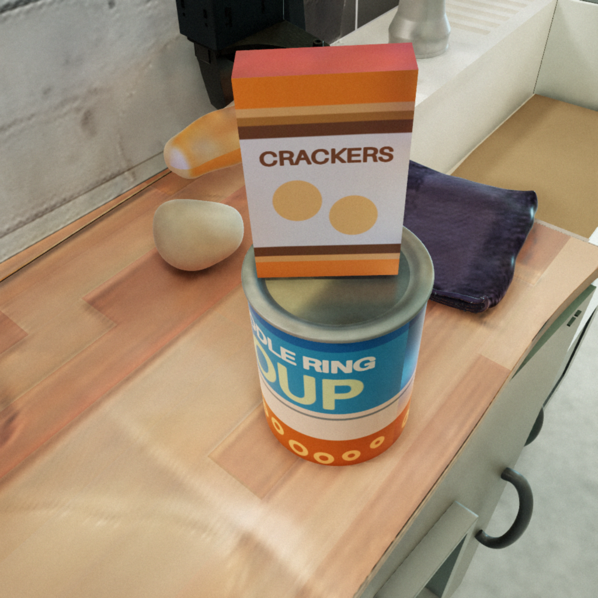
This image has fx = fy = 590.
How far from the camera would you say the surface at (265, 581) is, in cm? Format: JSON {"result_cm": 20.8}
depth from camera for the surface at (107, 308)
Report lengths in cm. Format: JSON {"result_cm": 30.5}
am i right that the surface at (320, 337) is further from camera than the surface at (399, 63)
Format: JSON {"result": true}
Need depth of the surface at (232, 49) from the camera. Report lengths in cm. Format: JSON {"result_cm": 28.9}
